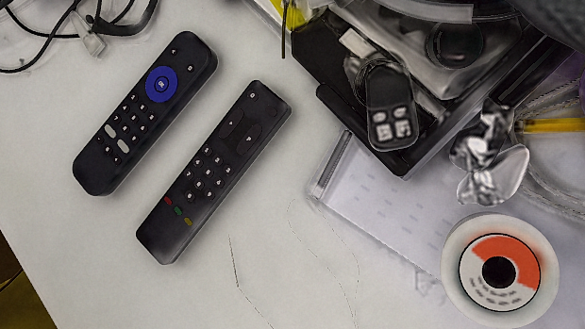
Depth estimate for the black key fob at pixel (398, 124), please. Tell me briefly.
Somewhere near 26.3 cm.
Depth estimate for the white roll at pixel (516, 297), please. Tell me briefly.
Somewhere near 17.3 cm.
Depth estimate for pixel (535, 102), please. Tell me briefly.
Somewhere near 27.2 cm.
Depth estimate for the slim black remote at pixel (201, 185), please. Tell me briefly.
Somewhere near 33.5 cm.
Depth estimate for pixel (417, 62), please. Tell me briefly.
Somewhere near 27.0 cm.
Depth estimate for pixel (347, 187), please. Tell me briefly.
Somewhere near 31.4 cm.
